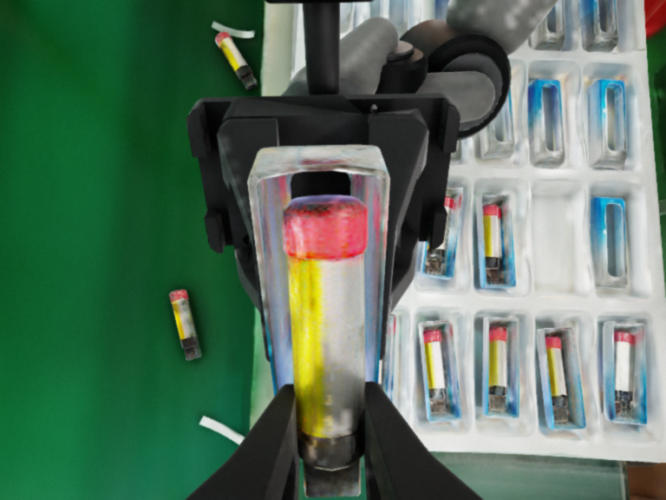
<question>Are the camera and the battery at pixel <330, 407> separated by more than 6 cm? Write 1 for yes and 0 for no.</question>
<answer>1</answer>
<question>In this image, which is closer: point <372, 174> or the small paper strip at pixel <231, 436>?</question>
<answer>Point <372, 174></answer>
